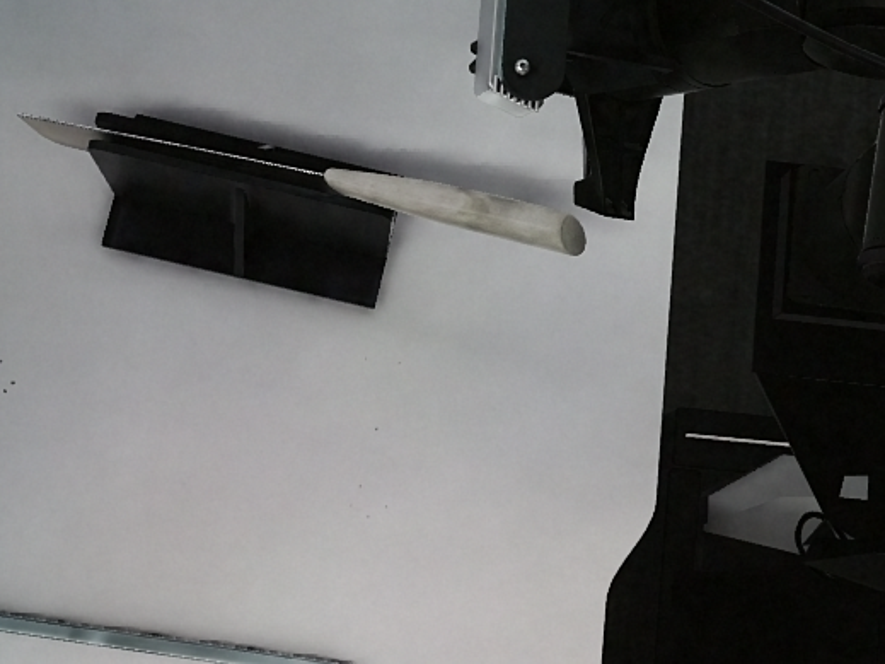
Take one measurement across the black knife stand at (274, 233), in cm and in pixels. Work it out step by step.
Real span ≈ 15.8 cm
Opposite edges: (114, 196), (386, 259)
Apparent span = √((386 - 114)² + (259 - 196)²) = 279 px
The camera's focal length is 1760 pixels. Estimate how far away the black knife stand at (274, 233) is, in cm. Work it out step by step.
Distance = focal length × real span / apparent span = 1760 × 15.8 / 279 = 99.7 cm
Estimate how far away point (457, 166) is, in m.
1.019
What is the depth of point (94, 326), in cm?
98.7
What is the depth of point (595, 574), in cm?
98.4
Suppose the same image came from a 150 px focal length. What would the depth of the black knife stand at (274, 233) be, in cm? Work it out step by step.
Distance = focal length × real span / apparent span = 150 × 15.8 / 279 = 8.5 cm
